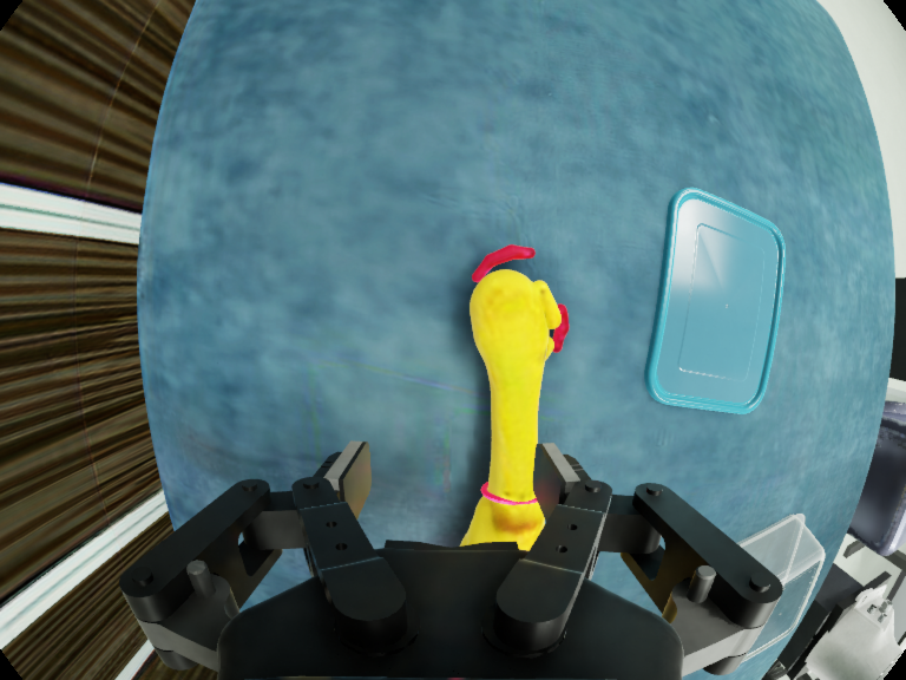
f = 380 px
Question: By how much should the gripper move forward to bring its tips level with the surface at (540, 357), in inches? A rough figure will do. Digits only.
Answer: 2

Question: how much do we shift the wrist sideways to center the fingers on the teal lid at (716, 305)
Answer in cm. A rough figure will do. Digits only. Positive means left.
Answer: -17

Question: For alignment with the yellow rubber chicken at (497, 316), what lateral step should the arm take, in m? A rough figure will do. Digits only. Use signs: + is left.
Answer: -0.02

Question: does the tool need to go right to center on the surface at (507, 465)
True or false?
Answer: True

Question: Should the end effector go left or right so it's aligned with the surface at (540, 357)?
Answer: right

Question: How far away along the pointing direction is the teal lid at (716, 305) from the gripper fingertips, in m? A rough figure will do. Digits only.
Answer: 0.07

